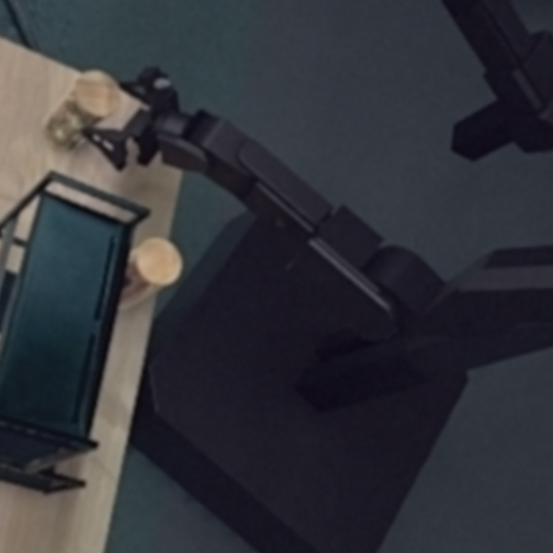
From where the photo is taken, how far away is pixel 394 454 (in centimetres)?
228.4

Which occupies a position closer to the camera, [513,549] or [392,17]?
[513,549]

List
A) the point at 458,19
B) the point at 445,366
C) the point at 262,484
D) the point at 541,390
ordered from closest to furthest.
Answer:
the point at 458,19, the point at 445,366, the point at 262,484, the point at 541,390

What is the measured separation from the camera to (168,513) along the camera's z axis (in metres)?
2.25

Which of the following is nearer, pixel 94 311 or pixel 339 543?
pixel 94 311

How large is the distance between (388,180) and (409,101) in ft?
0.81

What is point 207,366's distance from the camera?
210.6cm

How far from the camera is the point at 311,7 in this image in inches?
110.48

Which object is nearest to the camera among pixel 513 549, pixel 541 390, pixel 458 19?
pixel 458 19

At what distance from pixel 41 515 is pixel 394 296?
574mm

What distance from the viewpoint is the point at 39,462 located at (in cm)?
134.6

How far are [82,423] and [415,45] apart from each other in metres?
1.97

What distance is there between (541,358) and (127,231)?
1818 mm

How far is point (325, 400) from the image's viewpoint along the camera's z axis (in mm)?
2164

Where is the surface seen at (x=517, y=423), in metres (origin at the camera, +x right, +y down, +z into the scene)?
(0.611, 0.373, 2.810)

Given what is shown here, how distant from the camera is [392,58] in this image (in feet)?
9.54

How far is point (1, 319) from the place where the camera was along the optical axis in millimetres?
1551

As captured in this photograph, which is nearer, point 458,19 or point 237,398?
point 458,19

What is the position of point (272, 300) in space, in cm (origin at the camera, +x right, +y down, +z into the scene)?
(-0.8, 4.9, 222.3)

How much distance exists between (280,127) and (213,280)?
62.8 cm

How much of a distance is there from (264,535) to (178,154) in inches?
38.67

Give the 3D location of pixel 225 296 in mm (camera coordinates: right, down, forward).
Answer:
(-100, 40, 2168)

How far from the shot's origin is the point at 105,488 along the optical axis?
1.58 metres
